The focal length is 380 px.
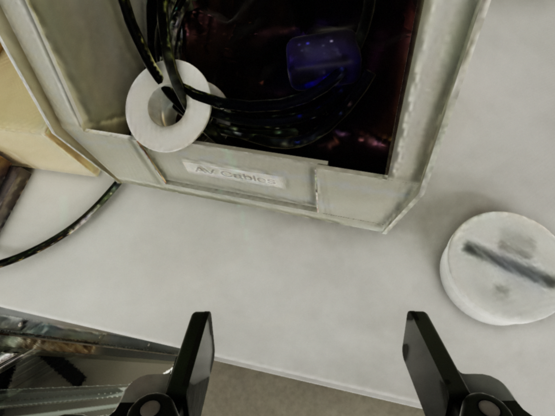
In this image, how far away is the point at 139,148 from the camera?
0.217 metres

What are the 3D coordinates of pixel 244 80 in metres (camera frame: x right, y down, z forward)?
(-0.020, -0.078, 0.229)

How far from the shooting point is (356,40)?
0.627 feet

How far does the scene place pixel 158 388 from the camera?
109 millimetres

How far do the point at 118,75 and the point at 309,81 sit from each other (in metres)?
0.124

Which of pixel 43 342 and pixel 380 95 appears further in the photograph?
pixel 43 342

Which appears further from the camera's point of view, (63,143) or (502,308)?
(63,143)

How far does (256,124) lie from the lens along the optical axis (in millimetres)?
204

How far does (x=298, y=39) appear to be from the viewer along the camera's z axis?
0.196 meters

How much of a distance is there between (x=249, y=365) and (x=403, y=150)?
1028 millimetres

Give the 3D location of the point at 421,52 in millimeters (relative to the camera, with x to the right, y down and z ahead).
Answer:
(52, -56, 136)

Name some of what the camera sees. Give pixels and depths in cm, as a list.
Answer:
- black cord [29,252]: 27.8 cm

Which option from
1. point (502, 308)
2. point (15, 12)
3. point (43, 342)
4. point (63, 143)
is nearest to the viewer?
point (15, 12)

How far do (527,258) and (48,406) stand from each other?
834mm

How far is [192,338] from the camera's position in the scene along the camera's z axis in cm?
12.4

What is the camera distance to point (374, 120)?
0.696ft

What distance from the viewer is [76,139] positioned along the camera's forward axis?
0.229m

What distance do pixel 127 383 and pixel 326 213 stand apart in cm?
90.1
